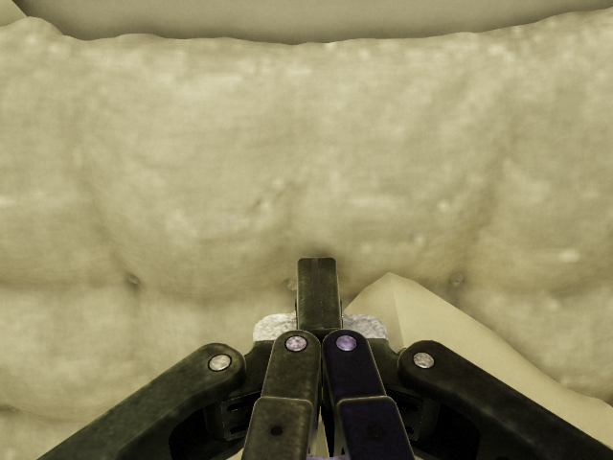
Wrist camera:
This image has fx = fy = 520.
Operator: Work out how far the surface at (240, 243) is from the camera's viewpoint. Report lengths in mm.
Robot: approximately 161mm
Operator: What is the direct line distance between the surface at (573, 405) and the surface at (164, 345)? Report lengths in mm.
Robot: approximately 147mm
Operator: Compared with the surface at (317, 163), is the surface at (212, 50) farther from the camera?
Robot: yes
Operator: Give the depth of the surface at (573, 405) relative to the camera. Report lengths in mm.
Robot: approximately 178mm
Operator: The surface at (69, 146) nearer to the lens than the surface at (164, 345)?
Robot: yes
